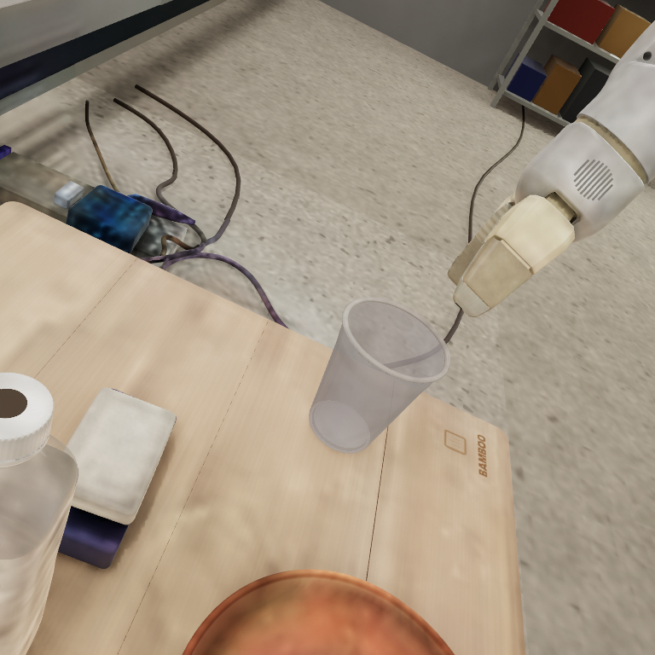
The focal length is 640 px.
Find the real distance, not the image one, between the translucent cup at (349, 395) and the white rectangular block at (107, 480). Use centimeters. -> around 21.2 centimetres
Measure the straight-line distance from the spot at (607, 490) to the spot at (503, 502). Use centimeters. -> around 100.5 centimetres
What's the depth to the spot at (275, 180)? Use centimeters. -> around 199.5 centimetres
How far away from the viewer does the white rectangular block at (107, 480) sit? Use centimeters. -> around 43.5 centimetres
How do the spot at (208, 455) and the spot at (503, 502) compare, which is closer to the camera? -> the spot at (208, 455)
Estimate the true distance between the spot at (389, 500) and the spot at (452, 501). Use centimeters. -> around 7.2 centimetres
